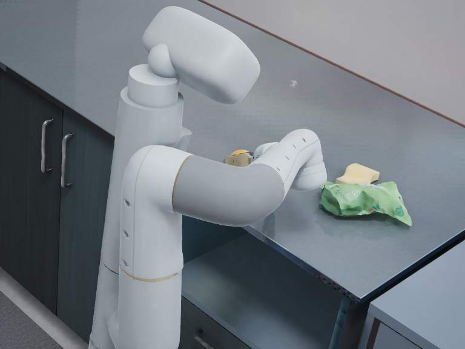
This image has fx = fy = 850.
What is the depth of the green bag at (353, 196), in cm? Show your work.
Physical size ≈ 19.6 cm
Endpoints: (322, 192), (403, 204)
Size in the image = sqrt((403 - 322)^2 + (204 - 192)^2) = 82 px
Depth = focal length * physical size / size in the image = 850 * 19.6 / 82 = 203.2 cm
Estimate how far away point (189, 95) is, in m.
2.401
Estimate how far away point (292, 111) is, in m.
2.402
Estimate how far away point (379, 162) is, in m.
2.214
